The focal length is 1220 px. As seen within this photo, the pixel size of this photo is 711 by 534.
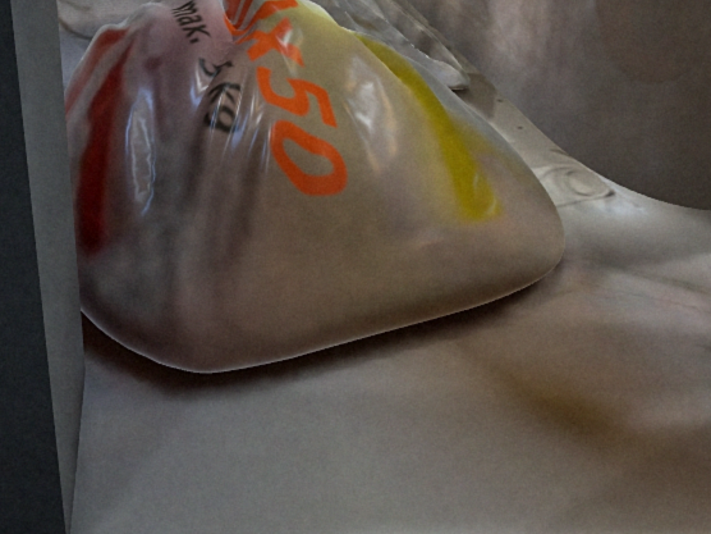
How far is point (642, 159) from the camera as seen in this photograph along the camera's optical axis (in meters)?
0.935

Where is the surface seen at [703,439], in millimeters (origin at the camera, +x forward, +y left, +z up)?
(760, -218, -108)

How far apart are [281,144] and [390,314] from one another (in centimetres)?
12.8

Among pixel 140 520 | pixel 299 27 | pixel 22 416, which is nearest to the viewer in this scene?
pixel 22 416

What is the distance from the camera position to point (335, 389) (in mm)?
767

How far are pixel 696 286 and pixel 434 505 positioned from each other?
0.295 meters

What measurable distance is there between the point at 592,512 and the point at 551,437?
60 millimetres

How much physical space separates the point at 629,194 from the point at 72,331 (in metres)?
0.480

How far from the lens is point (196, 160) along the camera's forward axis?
742 mm

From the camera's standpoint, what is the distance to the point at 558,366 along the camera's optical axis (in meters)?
0.801

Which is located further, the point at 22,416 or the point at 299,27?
the point at 299,27

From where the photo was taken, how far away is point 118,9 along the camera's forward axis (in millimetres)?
1123

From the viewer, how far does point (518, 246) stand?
815mm

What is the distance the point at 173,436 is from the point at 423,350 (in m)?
0.177

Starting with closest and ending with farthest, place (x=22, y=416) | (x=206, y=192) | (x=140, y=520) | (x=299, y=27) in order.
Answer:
1. (x=22, y=416)
2. (x=140, y=520)
3. (x=206, y=192)
4. (x=299, y=27)

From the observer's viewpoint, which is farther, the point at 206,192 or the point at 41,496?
the point at 206,192

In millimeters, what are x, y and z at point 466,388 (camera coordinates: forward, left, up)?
(778, -70, -77)

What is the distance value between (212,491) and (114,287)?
0.454 ft

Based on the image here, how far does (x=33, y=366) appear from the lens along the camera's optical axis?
0.563 meters

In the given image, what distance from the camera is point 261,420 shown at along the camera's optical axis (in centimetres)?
74.1

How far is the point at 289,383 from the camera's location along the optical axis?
76.8cm

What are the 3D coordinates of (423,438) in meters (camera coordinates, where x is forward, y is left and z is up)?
(0.741, -0.042, -0.104)

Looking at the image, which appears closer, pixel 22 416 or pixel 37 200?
pixel 37 200
